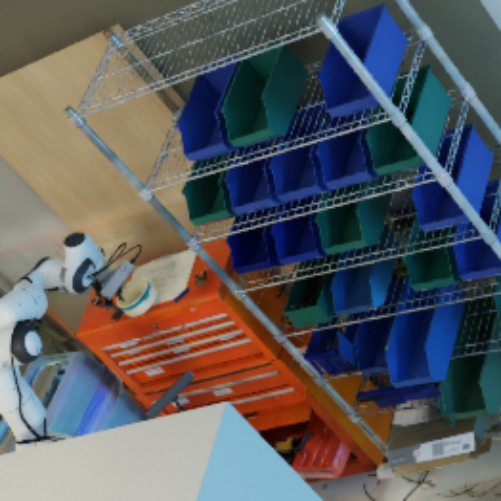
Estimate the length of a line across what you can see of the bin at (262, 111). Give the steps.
True size ≈ 19.8 cm
Edge pixels: (231, 84), (296, 109)
Apparent size = √((296 − 231)² + (109 − 84)²) = 70 px
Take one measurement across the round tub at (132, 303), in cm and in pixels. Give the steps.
True size ≈ 12.8 cm
Edge pixels: (122, 311), (151, 283)
Apparent size = √((151 − 122)² + (311 − 283)²) = 40 px
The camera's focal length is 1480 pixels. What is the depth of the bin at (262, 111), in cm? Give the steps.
Distance from the camera = focal length × true size ÷ apparent size = 1480 × 19.8 ÷ 70 = 418.6 cm
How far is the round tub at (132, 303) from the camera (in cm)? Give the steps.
Distance from the camera = focal length × true size ÷ apparent size = 1480 × 12.8 ÷ 40 = 473.6 cm
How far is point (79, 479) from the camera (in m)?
2.963
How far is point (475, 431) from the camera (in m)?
4.652
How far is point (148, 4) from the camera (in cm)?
421.6
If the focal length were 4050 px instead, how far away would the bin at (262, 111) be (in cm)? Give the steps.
Distance from the camera = focal length × true size ÷ apparent size = 4050 × 19.8 ÷ 70 = 1145.6 cm
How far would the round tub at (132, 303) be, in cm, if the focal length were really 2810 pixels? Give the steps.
Distance from the camera = focal length × true size ÷ apparent size = 2810 × 12.8 ÷ 40 = 899.2 cm
